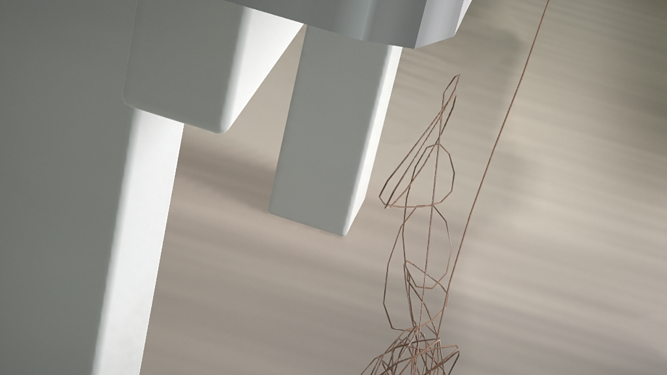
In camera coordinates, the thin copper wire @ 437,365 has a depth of 0.35 metres.
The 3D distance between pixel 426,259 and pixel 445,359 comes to 0.03 metres.
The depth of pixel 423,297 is 0.37 metres.
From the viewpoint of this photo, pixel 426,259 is 0.37 metres away.
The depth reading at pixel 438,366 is 0.37 metres.
